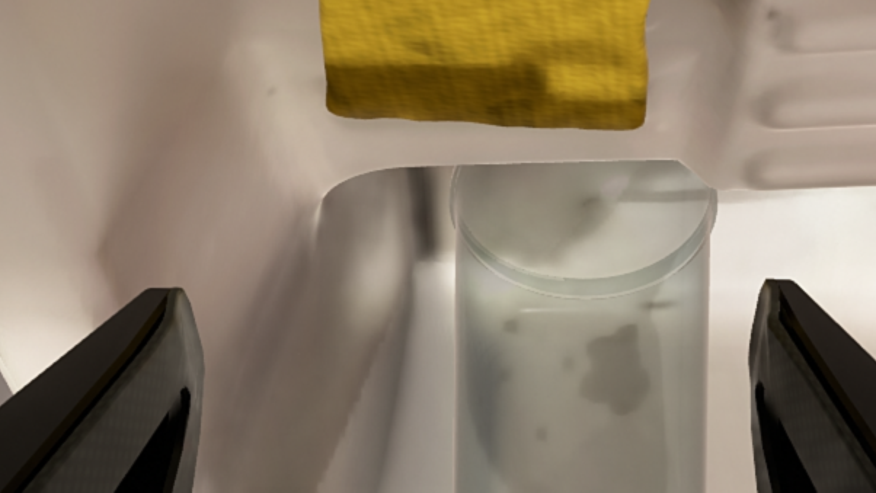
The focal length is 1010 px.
What left-right shift would put the TCP in line with pixel column 38, row 243 in cm? A rough figure will do.
Left by 7 cm
From the wrist camera view, how far is pixel column 98, row 95 from the fingertips in cm? A rough figure will do.
Approximately 7 cm
How far back from the lens is pixel column 38, row 243 in cm? A rough figure will do.
Approximately 15 cm
